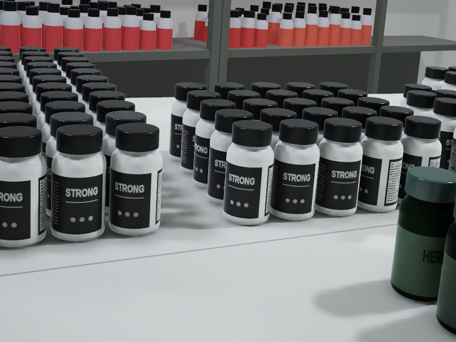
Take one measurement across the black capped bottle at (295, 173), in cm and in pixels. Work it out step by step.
Physical size: about 10.6 cm
Endpoints: (292, 219), (299, 119)
Size in the image = sqrt((299 - 292)^2 + (219 - 119)^2) = 100 px
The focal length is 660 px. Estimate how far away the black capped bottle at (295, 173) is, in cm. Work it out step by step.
Distance from the camera = focal length * physical size / size in the image = 660 * 10.6 / 100 = 70.0 cm
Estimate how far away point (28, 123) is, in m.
0.617
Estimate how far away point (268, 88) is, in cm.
88.2
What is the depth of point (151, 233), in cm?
63.2
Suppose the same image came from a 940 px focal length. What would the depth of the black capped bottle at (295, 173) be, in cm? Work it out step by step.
Distance from the camera = focal length * physical size / size in the image = 940 * 10.6 / 100 = 99.6 cm
